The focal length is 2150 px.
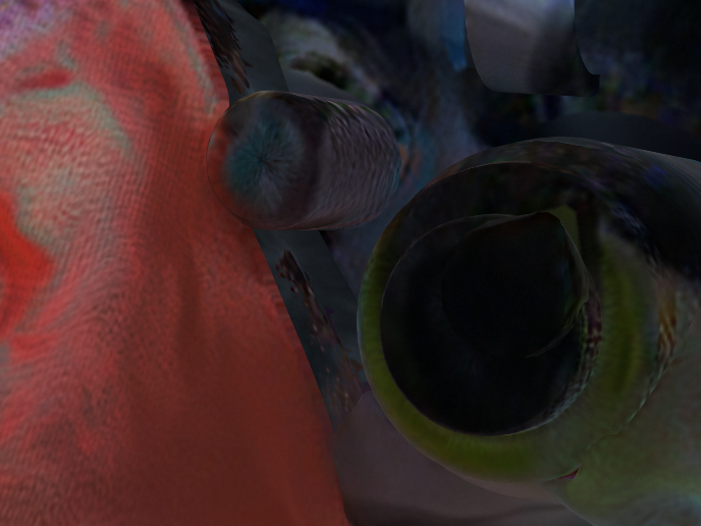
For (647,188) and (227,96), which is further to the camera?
(227,96)

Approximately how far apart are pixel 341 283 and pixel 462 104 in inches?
1.81

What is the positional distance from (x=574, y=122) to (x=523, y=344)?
0.397 feet

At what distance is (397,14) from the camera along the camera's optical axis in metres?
0.458

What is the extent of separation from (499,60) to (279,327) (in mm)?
73

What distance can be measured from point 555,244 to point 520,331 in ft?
0.052

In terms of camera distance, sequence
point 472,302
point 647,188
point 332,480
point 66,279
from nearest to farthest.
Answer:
point 472,302
point 647,188
point 332,480
point 66,279

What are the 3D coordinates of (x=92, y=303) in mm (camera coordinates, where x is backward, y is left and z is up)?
(-427, 51, -8)

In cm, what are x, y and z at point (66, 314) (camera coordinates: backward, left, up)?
(-42.0, 5.6, -1.0)

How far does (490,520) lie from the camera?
15.10 inches

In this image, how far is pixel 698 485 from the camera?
35.1 centimetres

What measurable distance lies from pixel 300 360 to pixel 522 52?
0.078 metres

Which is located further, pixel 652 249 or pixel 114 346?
pixel 114 346

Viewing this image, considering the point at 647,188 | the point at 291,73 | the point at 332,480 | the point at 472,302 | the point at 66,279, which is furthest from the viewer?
the point at 291,73

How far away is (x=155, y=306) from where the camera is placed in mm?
421

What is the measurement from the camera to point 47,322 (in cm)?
41.6

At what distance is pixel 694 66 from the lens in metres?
0.433

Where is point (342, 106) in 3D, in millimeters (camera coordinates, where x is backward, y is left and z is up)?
(-425, 2, 31)

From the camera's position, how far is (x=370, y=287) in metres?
0.357

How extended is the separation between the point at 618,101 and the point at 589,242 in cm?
10.3

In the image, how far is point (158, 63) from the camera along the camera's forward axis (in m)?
0.417

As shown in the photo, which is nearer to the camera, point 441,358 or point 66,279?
point 441,358

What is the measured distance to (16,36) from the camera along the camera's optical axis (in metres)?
0.406
